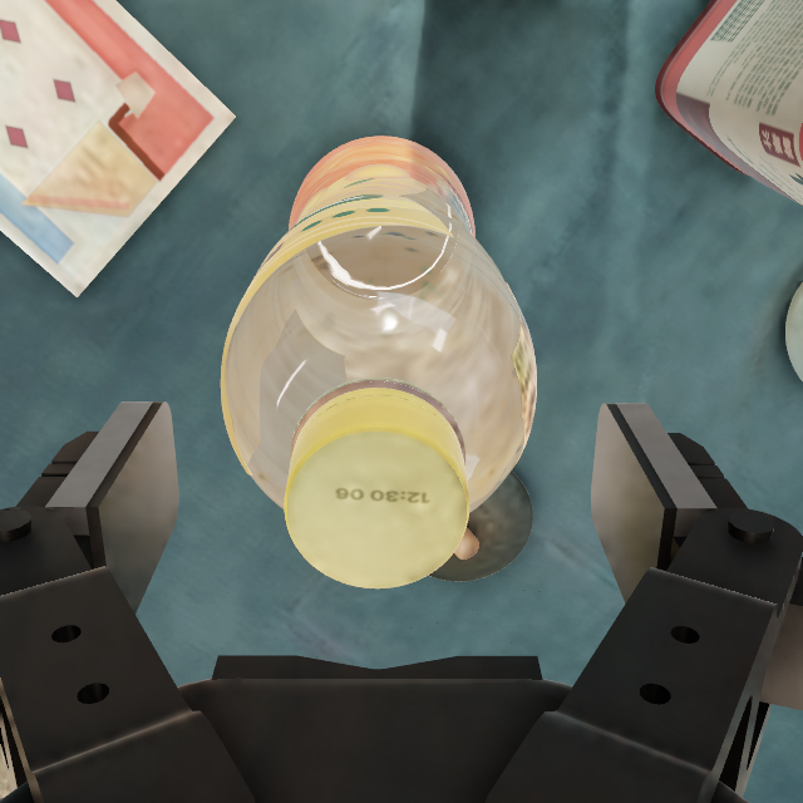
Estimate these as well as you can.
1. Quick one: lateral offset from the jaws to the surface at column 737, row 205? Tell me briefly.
5.1 in right, roughly.
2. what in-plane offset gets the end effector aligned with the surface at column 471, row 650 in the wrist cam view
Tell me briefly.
Shift it 1.4 in right and 8.0 in down.
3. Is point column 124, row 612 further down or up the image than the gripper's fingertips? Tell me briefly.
In the image, point column 124, row 612 appears further down.
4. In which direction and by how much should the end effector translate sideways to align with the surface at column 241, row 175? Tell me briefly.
My estimate is 2.2 in left.
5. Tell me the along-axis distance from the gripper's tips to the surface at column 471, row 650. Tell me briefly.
8.3 in or so.
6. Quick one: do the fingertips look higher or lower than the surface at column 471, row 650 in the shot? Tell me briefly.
The fingertips are higher in the shot.
